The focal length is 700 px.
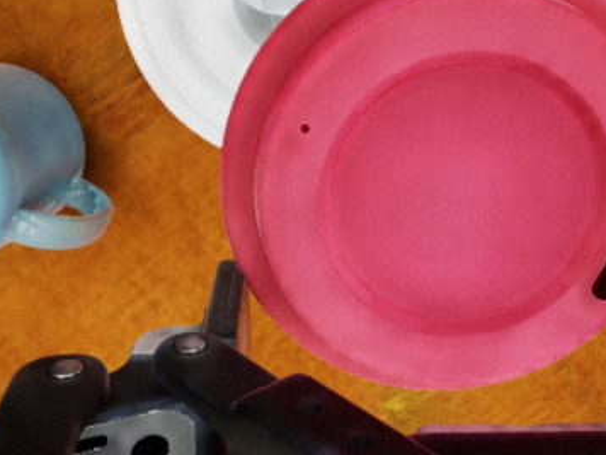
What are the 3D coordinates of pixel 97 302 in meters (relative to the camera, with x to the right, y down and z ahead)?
(-0.104, 0.038, 0.355)

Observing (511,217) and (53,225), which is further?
(53,225)

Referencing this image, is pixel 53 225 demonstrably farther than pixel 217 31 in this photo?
Yes

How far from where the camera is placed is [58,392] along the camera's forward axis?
4.01 inches

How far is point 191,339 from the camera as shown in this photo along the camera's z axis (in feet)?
0.374

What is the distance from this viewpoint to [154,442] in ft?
0.363

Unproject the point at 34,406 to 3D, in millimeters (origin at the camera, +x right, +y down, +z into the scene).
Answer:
(-37, 25, 99)

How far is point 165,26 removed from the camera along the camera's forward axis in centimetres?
19.1

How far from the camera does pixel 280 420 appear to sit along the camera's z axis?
0.088 meters

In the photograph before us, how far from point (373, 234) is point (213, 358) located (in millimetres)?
44

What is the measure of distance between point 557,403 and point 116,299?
0.239 meters

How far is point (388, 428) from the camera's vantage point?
0.284 ft

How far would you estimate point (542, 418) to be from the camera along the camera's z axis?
37.9 cm

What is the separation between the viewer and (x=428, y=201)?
0.137m

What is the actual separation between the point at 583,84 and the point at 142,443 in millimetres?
97

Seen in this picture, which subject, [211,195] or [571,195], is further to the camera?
[211,195]

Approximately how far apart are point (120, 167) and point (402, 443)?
0.278 metres
